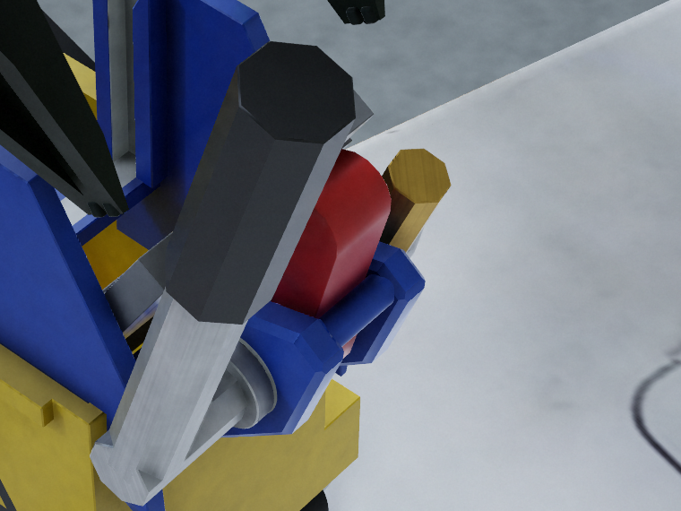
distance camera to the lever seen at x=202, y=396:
0.45 m.
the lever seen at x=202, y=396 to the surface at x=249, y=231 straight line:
0.06 m.
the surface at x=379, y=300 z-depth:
0.49 m.
